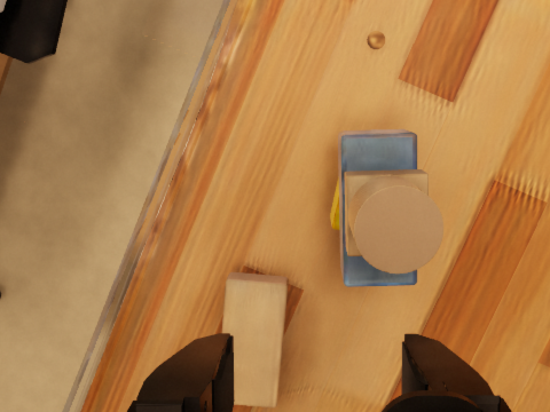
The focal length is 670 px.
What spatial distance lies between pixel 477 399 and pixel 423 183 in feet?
0.35

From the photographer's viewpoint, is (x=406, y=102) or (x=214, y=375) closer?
(x=214, y=375)

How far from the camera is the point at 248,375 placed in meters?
0.32

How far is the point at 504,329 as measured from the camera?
0.32 metres

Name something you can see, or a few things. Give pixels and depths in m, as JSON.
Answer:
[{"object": "plain wooden block", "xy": [262, 314], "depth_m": 0.310}]

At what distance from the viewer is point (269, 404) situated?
1.041 ft

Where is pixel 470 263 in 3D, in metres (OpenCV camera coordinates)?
(0.095, 0.028, 0.318)

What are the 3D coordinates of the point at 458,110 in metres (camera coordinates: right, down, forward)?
(0.086, -0.045, 0.307)

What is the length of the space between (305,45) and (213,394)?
188 mm

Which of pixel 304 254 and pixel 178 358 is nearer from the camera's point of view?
pixel 178 358

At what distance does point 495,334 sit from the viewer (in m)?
0.32

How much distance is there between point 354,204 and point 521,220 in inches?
4.91

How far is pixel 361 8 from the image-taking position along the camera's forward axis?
30.2 cm

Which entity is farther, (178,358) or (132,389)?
(132,389)

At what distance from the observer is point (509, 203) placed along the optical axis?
31.3 cm

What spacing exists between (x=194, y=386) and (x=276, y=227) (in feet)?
0.54

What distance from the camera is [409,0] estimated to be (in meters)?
0.30

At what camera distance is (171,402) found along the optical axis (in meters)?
0.15
